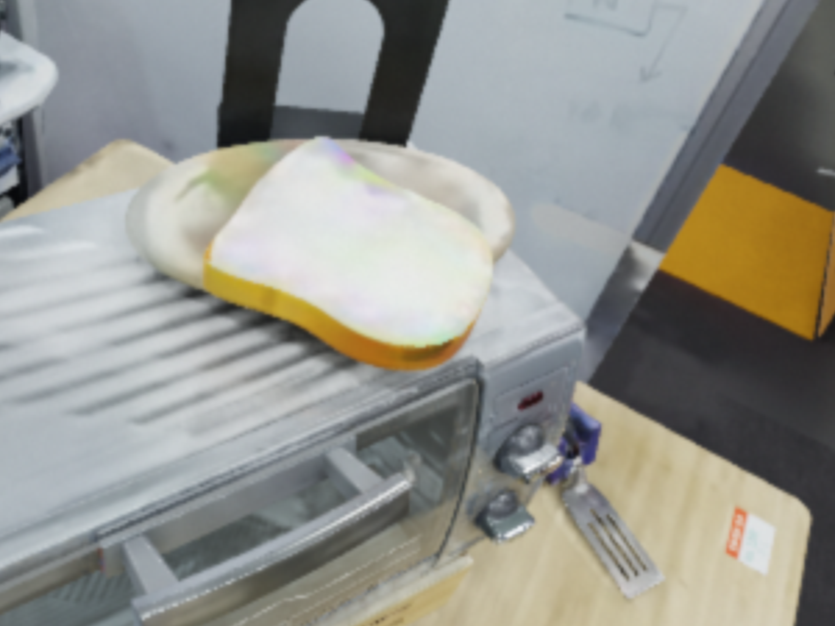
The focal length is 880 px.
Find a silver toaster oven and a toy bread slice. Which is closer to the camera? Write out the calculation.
Silver toaster oven: at (101, 535), depth ≈ 36.9 cm
Toy bread slice: at (432, 282), depth ≈ 43.5 cm
Comparison: 36.9 < 43.5
Answer: silver toaster oven
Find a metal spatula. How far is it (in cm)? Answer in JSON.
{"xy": [577, 496], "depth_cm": 71.4}
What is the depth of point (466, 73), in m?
1.186
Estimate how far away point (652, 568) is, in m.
0.687
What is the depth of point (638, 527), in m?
0.715
